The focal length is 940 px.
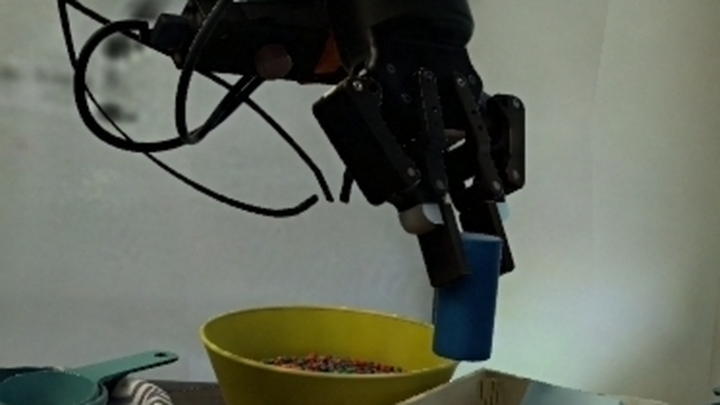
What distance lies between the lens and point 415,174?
17.46 inches

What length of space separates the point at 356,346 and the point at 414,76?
0.292 m

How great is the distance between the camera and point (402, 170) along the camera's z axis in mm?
438

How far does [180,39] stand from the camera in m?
0.503

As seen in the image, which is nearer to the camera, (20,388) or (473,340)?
(473,340)

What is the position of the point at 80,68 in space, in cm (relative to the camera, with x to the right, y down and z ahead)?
(-13.9, -6.7, 46.8)

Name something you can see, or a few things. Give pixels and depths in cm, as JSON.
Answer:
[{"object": "teal utensil", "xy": [43, 390], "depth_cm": 58.8}, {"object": "blue cylinder", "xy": [456, 319], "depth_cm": 45.6}]

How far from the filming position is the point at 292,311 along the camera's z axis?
70.7 centimetres

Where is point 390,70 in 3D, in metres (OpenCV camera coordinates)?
(0.015, -0.065, 0.463)

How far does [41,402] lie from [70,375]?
24 millimetres

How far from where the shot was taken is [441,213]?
17.85 inches

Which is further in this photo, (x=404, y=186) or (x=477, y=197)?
(x=477, y=197)

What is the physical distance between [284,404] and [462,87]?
21.6 cm

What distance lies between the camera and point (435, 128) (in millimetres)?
459

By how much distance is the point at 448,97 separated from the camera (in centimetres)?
48.6

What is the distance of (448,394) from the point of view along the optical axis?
0.559 metres

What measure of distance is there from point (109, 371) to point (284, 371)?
0.127 meters

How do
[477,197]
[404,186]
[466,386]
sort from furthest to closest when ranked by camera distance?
1. [466,386]
2. [477,197]
3. [404,186]
